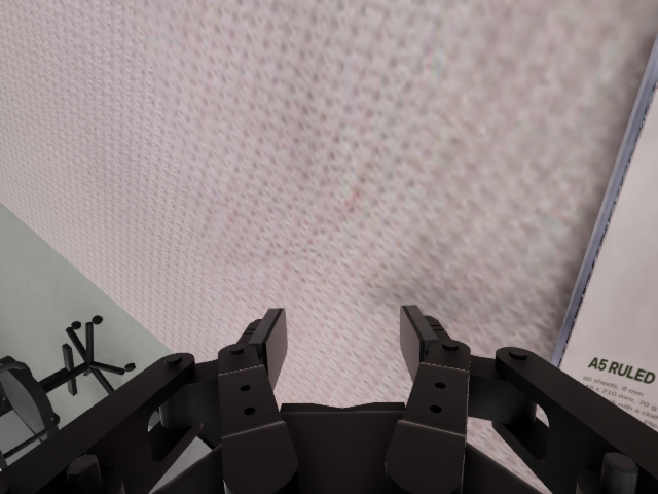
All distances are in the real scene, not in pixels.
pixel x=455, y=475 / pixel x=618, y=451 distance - 3.9 cm
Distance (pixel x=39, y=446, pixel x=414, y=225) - 14.9 cm
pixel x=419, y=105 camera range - 14.7 cm
